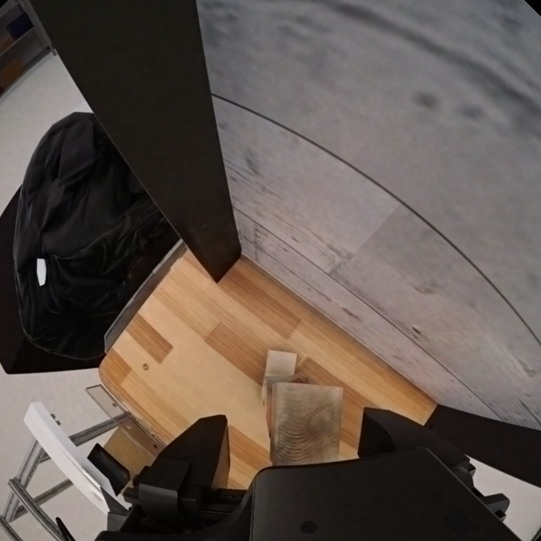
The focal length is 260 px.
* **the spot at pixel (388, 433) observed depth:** 6.7 centimetres.
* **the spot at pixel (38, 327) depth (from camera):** 27.7 centimetres.
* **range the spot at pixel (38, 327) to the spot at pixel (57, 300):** 5.7 centimetres.
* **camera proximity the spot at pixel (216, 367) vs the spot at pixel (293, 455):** The spot at pixel (293, 455).
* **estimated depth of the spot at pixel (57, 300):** 29.2 centimetres.
